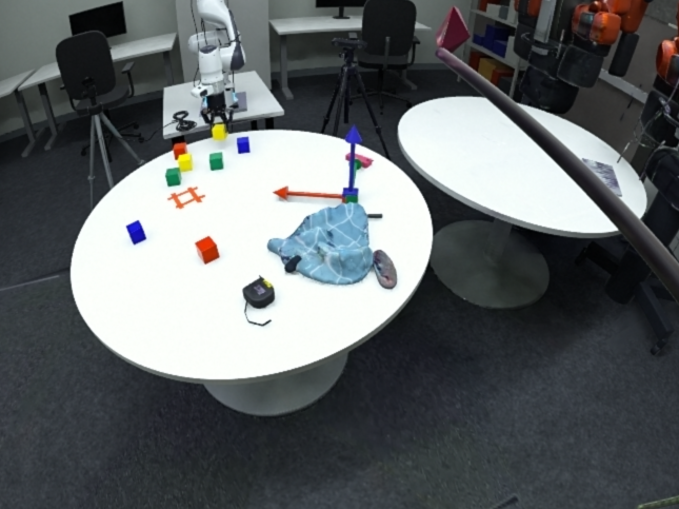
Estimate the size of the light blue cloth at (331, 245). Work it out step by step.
Physical span ≈ 26.1 cm
Endpoints: (277, 254), (369, 240)
Apparent span = √((369 − 277)² + (254 − 240)²) = 93 px
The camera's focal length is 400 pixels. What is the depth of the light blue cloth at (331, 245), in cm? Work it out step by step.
Depth = focal length × physical span ÷ apparent span = 400 × 26.1 ÷ 93 = 112.3 cm
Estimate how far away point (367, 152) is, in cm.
156.0
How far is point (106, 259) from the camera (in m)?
1.024
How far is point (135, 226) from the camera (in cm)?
107.0
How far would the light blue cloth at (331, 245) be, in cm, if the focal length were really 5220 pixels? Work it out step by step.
Depth = focal length × physical span ÷ apparent span = 5220 × 26.1 ÷ 93 = 1465.0 cm
